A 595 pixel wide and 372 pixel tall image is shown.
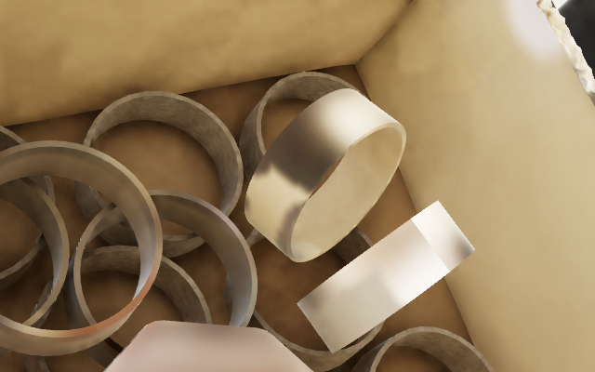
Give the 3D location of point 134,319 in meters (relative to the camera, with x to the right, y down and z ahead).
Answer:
(-0.081, 0.066, 0.424)

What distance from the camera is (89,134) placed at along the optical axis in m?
0.42

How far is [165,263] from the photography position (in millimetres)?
408

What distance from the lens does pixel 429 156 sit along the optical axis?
0.50m

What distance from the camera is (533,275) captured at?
449 millimetres

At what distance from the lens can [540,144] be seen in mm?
429

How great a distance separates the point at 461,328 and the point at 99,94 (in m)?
0.24

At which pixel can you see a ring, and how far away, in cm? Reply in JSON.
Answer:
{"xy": [37, 211], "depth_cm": 37.9}

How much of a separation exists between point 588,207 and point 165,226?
214mm

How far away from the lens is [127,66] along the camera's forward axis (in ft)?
1.44

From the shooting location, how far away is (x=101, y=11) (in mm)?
389

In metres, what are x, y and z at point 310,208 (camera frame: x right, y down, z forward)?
(0.007, 0.012, 0.445)

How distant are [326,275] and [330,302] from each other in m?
0.10

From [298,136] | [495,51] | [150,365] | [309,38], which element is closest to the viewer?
[150,365]

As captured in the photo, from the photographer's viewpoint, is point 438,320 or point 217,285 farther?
point 438,320

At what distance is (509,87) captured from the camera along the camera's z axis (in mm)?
439

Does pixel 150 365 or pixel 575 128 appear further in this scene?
pixel 575 128

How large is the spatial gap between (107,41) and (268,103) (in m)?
0.12
